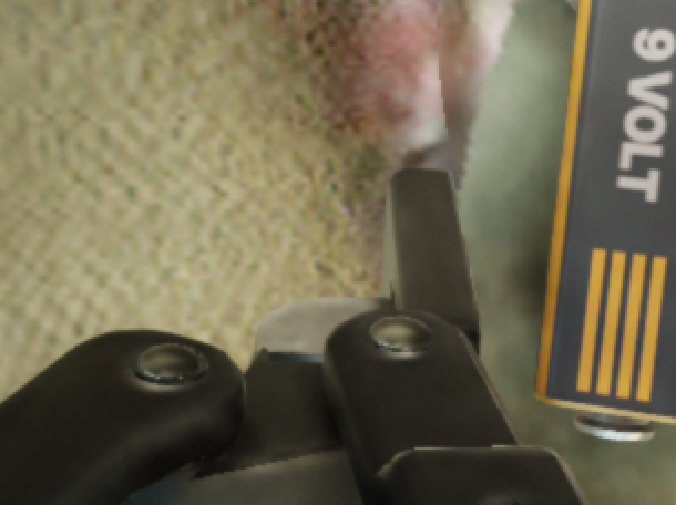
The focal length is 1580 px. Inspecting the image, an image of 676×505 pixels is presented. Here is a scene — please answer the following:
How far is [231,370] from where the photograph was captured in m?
0.12

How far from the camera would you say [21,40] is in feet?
0.48

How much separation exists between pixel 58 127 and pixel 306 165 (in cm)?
4.0

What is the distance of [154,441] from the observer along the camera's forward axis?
4.34 inches

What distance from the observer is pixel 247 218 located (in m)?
0.17

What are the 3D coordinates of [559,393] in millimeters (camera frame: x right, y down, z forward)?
(23, 14, 163)

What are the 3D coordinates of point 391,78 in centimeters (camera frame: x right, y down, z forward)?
(0.6, -2.1, 19.2)

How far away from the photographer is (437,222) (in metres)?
0.15

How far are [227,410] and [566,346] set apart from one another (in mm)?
56

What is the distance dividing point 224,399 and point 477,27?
8.7 centimetres

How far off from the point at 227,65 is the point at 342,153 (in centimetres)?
2.2

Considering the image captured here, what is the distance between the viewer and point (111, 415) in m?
0.11

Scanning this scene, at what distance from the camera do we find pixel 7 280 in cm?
14.2

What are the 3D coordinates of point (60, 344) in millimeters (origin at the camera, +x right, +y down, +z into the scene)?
(-25, 8, 145)

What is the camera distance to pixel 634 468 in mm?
187

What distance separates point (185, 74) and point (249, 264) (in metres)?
0.02

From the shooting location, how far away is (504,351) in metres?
0.19
